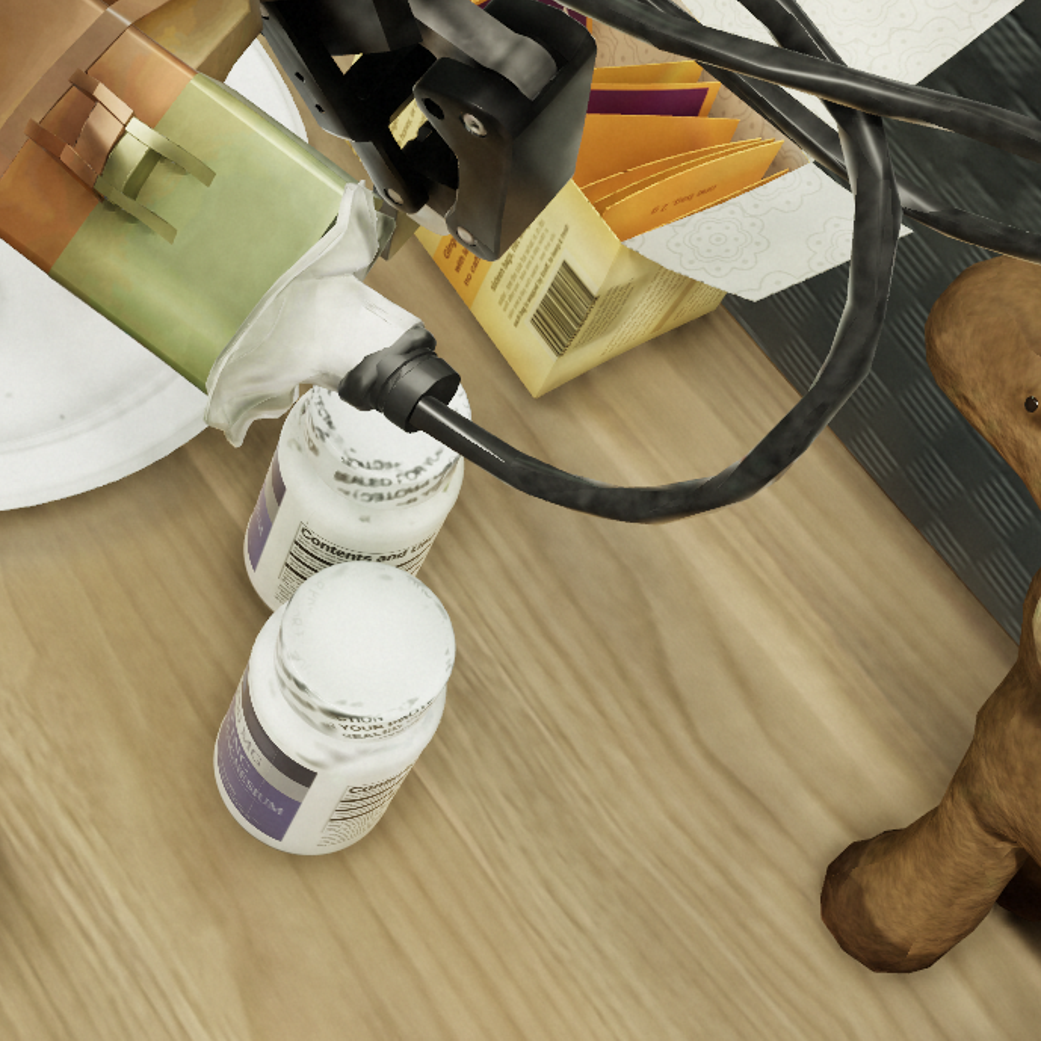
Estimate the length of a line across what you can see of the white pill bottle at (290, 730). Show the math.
Actual size ≈ 4.4 cm
Edges: (232, 699), (397, 788)
Size in pixels = sqrt((397 - 232)^2 + (788 - 699)^2) = 187 px
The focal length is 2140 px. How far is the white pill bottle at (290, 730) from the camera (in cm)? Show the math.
Distance = focal length * actual size / size in pixels = 2140 * 4.4 / 187 = 50.4 cm
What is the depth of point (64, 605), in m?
0.562
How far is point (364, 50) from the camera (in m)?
0.407
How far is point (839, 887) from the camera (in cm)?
53.8
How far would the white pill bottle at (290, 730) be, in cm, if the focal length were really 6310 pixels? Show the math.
Distance = focal length * actual size / size in pixels = 6310 * 4.4 / 187 = 148.5 cm
